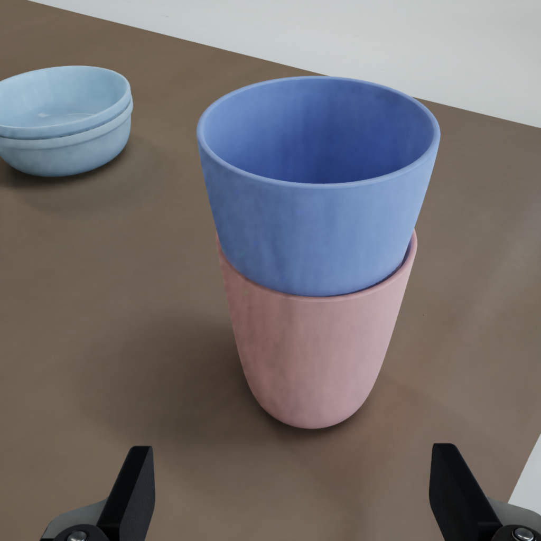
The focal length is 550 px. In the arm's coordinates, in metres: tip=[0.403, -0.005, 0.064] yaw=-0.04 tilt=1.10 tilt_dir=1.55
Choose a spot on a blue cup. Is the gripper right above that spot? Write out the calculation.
Blue cup: pixel (278, 149)
Where the gripper would land: (290, 538)
Offset right in the picture ≈ -0.003 m
Offset up in the picture ≈ 0.112 m
Picture right, in the arm's axes = (cos(yaw), sin(yaw)) = (cos(-0.04), sin(-0.04)) = (0.999, -0.040)
Picture up, in the arm's axes = (-sin(yaw), cos(yaw)) = (0.040, 0.999)
Move = offset right × picture right + offset up × picture up = -0.003 × (0.999, -0.040) + 0.112 × (0.040, 0.999) = (0.001, 0.112) m
New position = tip + move = (0.403, -0.005) + (0.001, 0.112) = (0.404, 0.107) m
Length of the move = √(0.001² + 0.112²) = 0.112 m
Lined up (within 0.02 m)? 0.112 ≥ 0.02, so no
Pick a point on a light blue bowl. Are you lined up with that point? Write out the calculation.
Light blue bowl: pixel (82, 99)
Where the gripper would land: (290, 538)
Offset right in the picture ≈ -0.179 m
Offset up in the picture ≈ 0.378 m
Picture right, in the arm's axes = (cos(yaw), sin(yaw)) = (cos(-0.04), sin(-0.04)) = (0.999, -0.040)
Picture up, in the arm's axes = (-sin(yaw), cos(yaw)) = (0.040, 0.999)
Move = offset right × picture right + offset up × picture up = -0.179 × (0.999, -0.040) + 0.378 × (0.040, 0.999) = (-0.164, 0.385) m
New position = tip + move = (0.403, -0.005) + (-0.164, 0.385) = (0.239, 0.380) m
Length of the move = √((-0.164)² + 0.385²) = 0.418 m
Lined up (within 0.02 m)? 0.418 ≥ 0.02, so no
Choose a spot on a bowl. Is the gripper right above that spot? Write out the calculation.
Bowl: pixel (58, 161)
Where the gripper would land: (290, 538)
Offset right in the picture ≈ -0.170 m
Offset up in the picture ≈ 0.272 m
Picture right, in the arm's axes = (cos(yaw), sin(yaw)) = (cos(-0.04), sin(-0.04)) = (0.999, -0.040)
Picture up, in the arm's axes = (-sin(yaw), cos(yaw)) = (0.040, 0.999)
Move = offset right × picture right + offset up × picture up = -0.170 × (0.999, -0.040) + 0.272 × (0.040, 0.999) = (-0.159, 0.279) m
New position = tip + move = (0.403, -0.005) + (-0.159, 0.279) = (0.244, 0.274) m
Length of the move = √((-0.159)² + 0.279²) = 0.321 m
Lined up (within 0.02 m)? 0.321 ≥ 0.02, so no
